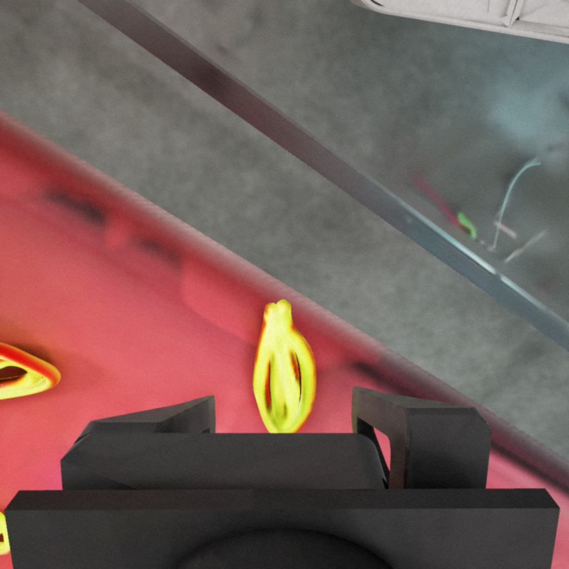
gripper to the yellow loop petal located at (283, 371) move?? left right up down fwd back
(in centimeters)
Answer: 0.0cm left, 0.3cm up, 2.7cm forward.
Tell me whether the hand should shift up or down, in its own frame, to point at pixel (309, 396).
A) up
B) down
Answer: B
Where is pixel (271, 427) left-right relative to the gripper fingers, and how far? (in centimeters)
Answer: 0.6cm left.
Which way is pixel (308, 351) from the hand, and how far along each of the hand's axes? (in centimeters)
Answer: 1.1cm right, 1.3cm up, 2.5cm forward.
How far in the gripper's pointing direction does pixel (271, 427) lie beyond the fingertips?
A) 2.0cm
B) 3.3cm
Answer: B
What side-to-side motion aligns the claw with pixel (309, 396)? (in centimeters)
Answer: 1.1cm right.
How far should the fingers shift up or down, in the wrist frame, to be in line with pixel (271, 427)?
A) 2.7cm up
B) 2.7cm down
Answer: B
